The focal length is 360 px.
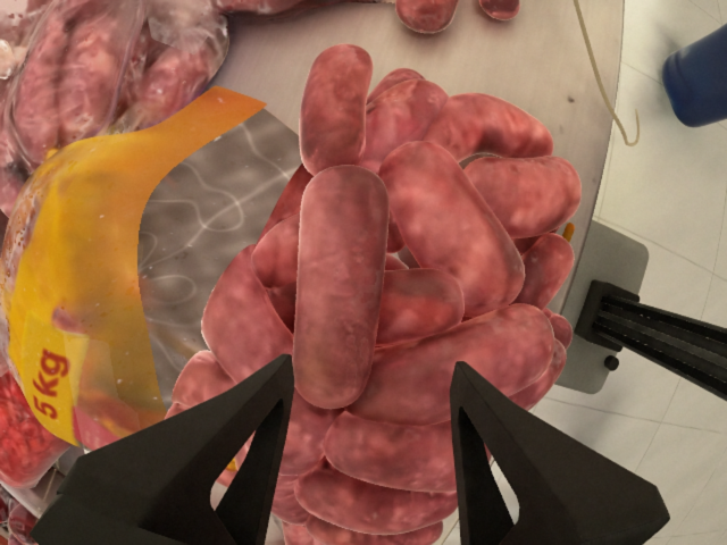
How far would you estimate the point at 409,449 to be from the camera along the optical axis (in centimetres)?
15.2

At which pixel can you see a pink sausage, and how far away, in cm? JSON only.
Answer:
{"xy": [329, 279], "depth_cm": 14.7}

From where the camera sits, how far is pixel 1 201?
181mm

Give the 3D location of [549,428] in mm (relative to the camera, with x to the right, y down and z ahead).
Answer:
(38, 32, 63)

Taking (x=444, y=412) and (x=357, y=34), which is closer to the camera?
(x=444, y=412)

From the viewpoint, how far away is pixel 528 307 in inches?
6.26

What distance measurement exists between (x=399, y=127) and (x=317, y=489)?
0.650ft

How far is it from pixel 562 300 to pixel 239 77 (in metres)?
0.314

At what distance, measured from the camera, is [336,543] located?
7.06 inches

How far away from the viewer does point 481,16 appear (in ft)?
0.773

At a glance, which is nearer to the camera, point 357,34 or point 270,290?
point 270,290

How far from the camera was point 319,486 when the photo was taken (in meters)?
0.171

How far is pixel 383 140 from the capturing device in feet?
0.596

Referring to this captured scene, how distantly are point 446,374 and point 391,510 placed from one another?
0.283 feet

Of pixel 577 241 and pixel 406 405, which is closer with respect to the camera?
pixel 406 405

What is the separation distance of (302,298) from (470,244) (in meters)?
0.079

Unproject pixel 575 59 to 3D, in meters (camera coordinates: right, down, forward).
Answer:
(0.175, -0.176, 0.229)

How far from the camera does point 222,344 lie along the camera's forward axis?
16.8cm
